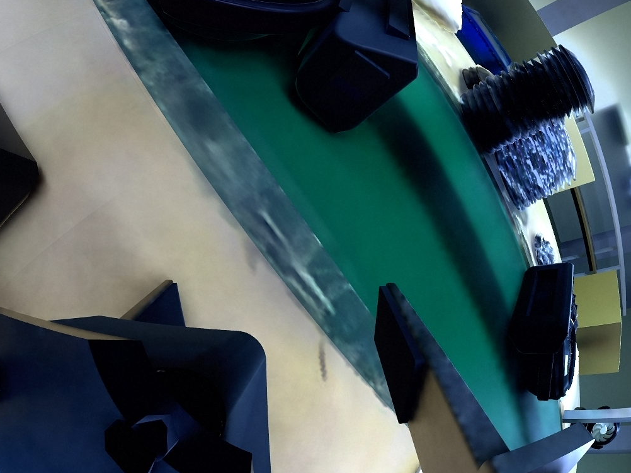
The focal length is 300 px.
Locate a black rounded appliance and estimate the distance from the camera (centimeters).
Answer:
(543, 335), 35.6 centimeters

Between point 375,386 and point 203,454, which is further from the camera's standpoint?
point 375,386

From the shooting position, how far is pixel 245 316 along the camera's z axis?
16.6 cm

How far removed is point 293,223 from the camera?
0.672ft

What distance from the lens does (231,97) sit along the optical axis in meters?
0.217

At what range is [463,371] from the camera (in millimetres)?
320

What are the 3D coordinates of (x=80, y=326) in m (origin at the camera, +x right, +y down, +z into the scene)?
(-0.022, 0.008, 0.021)

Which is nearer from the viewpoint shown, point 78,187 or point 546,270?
point 78,187

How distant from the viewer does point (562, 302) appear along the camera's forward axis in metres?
0.368

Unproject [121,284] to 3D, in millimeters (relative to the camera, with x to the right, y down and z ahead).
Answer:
(-101, 25, 131)

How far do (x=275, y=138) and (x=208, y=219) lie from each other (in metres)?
0.102

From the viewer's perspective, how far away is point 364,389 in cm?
20.2

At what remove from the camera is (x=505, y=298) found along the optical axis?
1.422ft

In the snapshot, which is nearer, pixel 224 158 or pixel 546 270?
pixel 224 158

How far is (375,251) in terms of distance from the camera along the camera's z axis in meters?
0.269

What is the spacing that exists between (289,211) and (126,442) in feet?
0.645

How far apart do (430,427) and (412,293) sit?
0.235 meters

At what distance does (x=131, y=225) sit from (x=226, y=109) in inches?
4.84
